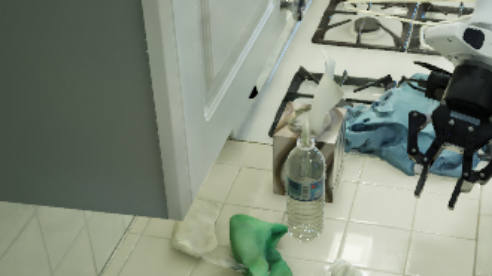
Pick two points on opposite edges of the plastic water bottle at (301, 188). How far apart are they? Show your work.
Actual span ≈ 6.1 cm
Opposite edges: (286, 188), (324, 188)
Span in pixels = 324 − 286 = 38 px
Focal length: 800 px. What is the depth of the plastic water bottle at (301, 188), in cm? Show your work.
Distance from the camera = focal length × actual span / span in pixels = 800 × 6.1 / 38 = 128.4 cm
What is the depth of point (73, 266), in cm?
117.5
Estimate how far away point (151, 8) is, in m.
0.560
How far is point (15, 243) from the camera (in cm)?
100.2
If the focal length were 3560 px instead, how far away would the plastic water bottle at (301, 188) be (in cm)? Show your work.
Distance from the camera = focal length × actual span / span in pixels = 3560 × 6.1 / 38 = 571.5 cm
